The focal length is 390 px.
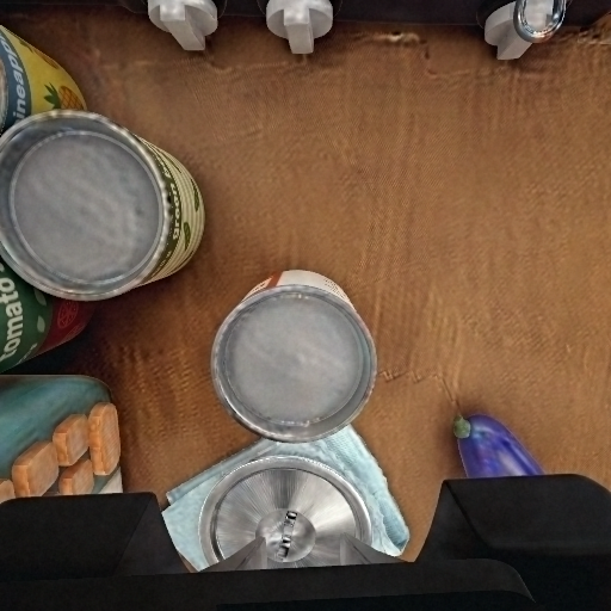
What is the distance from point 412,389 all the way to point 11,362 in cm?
19.0

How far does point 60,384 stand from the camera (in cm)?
16.9

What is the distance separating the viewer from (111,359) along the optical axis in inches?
8.39

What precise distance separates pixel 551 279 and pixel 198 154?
193 millimetres

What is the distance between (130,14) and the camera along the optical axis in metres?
0.18

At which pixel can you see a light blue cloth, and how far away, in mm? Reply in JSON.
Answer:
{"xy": [362, 473], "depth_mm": 224}

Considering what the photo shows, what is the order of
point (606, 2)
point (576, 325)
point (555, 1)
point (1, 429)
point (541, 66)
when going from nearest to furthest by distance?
point (555, 1), point (1, 429), point (606, 2), point (541, 66), point (576, 325)

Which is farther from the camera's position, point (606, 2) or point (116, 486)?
point (116, 486)

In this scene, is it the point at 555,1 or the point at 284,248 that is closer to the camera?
the point at 555,1

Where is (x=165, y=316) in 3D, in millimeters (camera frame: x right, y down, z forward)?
(-75, 6, 208)

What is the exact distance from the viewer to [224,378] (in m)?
0.16

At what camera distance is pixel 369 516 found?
21.8 centimetres

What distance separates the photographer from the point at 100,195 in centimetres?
14.9

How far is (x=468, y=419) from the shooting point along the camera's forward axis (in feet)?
0.68

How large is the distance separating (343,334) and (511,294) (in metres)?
0.11

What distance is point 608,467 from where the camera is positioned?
226 mm

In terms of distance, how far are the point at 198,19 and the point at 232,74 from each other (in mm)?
26

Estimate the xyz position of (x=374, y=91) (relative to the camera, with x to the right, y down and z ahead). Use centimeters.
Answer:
(3.3, -10.3, 18.7)

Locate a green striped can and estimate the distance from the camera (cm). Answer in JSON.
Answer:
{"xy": [187, 222], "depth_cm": 16.8}
